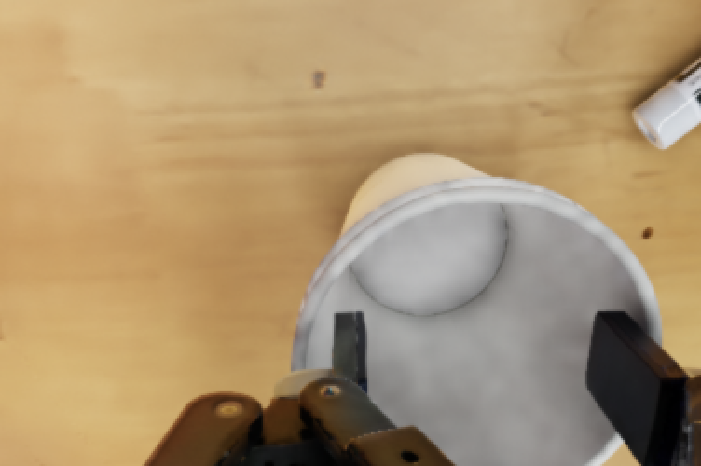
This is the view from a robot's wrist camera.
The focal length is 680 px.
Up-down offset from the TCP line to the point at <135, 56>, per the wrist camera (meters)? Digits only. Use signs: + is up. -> 0.061
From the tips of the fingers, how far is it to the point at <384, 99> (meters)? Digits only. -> 0.114
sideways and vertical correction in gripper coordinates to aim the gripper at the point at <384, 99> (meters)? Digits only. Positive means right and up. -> (-0.017, 0.047)
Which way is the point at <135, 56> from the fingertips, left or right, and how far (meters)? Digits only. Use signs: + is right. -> -0.107
